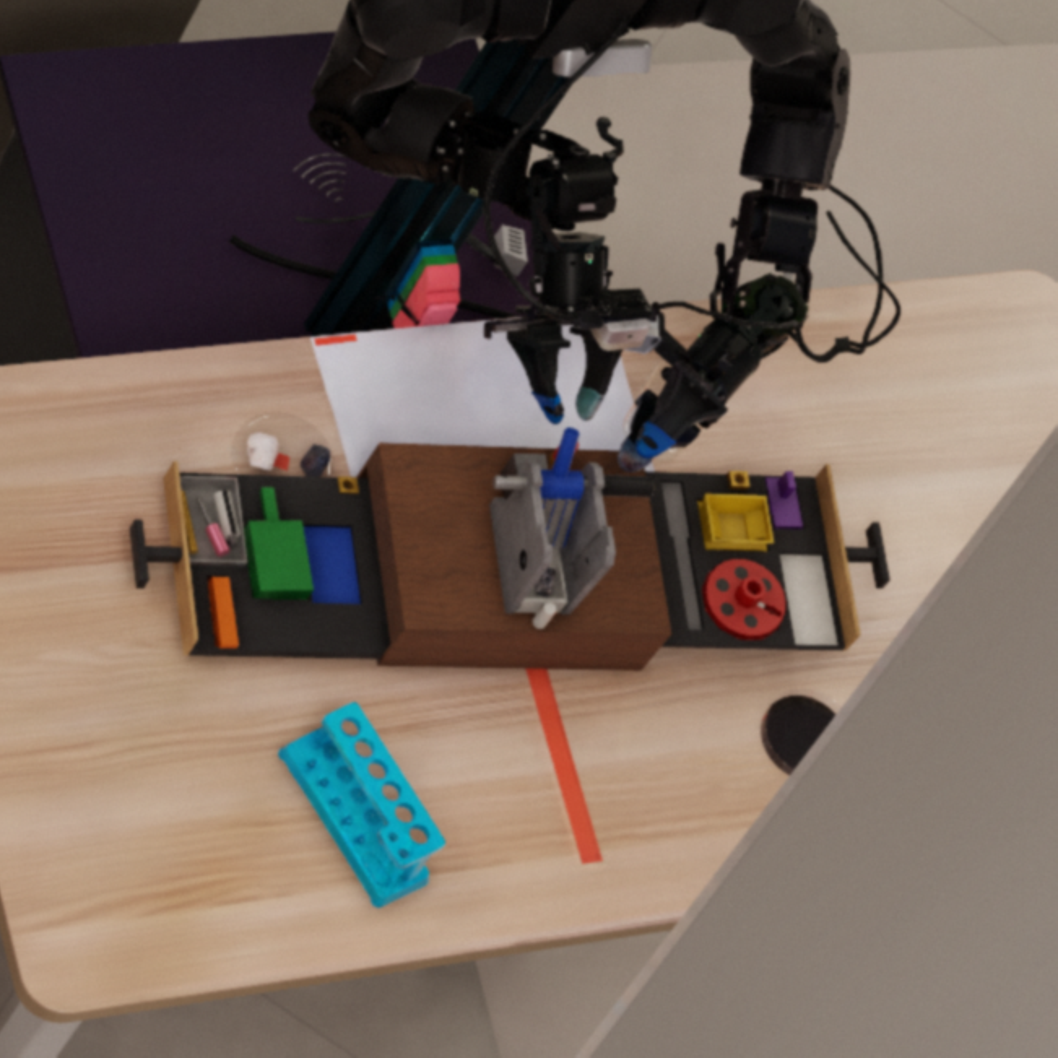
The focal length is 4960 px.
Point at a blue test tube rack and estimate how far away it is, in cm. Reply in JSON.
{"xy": [353, 829], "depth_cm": 425.6}
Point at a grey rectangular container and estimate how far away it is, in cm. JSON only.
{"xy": [236, 555], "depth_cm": 434.9}
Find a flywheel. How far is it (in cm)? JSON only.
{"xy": [746, 598], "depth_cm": 442.9}
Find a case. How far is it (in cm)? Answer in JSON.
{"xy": [424, 522], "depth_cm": 434.7}
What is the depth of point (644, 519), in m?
4.422
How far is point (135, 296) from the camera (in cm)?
471.8
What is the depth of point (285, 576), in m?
4.329
